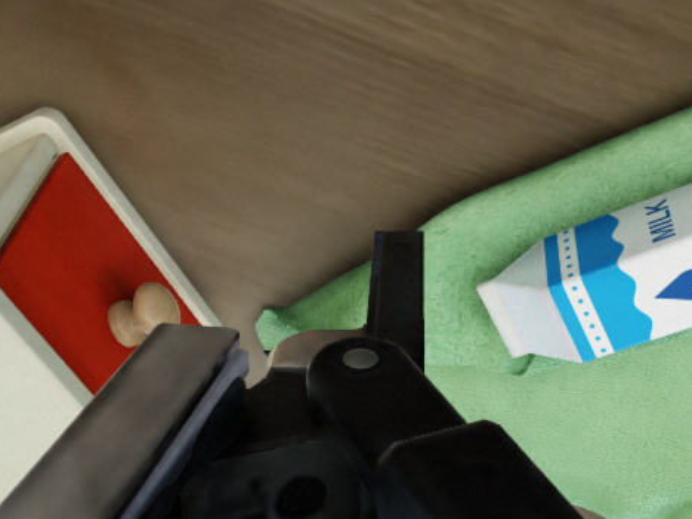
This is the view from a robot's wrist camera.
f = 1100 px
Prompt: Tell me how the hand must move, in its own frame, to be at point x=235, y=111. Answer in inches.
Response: Left by 3.9 inches, down by 2.1 inches, forward by 10.0 inches.

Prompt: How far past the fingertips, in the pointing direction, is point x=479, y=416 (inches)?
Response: 10.7 inches.

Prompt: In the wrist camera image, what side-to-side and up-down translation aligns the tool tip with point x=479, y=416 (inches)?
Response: Left by 0.0 inches, down by 8.1 inches.

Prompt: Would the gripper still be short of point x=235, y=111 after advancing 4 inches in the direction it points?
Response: Yes.

